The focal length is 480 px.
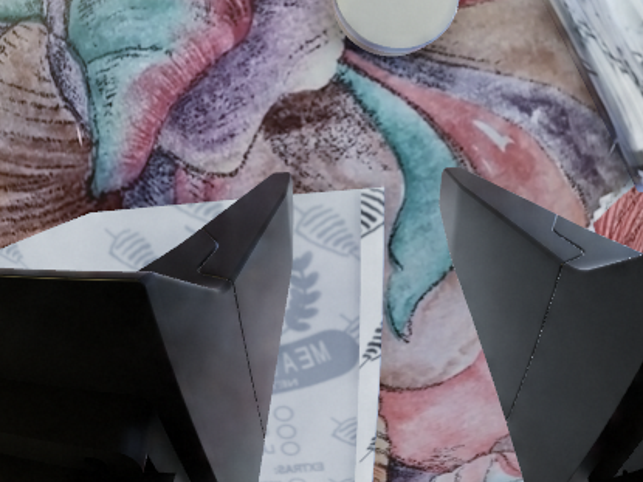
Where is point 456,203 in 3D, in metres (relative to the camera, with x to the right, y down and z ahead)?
(0.028, -0.007, 0.097)

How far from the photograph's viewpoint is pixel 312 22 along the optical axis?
0.498 feet

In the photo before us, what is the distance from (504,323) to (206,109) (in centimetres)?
12.3

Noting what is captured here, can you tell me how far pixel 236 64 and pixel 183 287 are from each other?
5.08 inches

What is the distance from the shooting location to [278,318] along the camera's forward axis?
0.091m

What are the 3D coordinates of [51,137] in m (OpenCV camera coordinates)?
(-0.104, -0.037, 0.163)

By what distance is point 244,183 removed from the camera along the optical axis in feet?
0.547

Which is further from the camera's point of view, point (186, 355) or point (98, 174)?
point (98, 174)

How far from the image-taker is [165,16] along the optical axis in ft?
0.496

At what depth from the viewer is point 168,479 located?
4.3 centimetres

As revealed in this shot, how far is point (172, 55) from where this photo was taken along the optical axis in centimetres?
15.5

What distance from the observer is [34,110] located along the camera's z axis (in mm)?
160

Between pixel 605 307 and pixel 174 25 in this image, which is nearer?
pixel 605 307

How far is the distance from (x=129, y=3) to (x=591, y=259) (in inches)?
6.47

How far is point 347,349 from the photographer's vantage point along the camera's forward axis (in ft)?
0.595

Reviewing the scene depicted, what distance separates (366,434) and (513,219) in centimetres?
14.3

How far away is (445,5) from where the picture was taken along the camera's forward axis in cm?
13.0

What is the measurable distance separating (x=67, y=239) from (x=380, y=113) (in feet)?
0.418

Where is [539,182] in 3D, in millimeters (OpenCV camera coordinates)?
(81, -20, 165)

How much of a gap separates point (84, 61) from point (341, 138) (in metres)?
0.100
